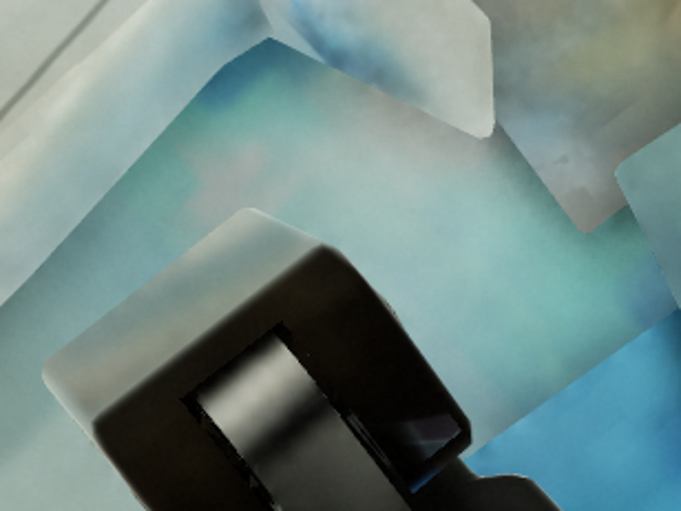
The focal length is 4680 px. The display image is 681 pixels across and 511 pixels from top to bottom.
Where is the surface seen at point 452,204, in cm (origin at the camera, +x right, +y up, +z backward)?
(1.3, 0.6, -54.4)

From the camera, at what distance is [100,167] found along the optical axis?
1.654 ft

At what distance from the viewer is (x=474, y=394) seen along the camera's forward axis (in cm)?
54.0

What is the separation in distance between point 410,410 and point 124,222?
0.135 m

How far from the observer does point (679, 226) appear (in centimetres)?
50.1

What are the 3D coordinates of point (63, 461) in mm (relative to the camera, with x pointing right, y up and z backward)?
(-32, -24, -535)

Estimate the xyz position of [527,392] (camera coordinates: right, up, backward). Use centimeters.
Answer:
(2.1, -1.6, -54.0)

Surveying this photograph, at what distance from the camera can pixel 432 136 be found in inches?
21.45

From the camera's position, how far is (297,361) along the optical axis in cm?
40.6

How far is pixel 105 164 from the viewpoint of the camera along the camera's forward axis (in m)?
0.504

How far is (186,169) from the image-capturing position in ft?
1.778

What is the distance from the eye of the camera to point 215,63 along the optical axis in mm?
508

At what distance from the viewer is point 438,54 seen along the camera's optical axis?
0.505 meters

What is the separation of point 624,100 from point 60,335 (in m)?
0.070
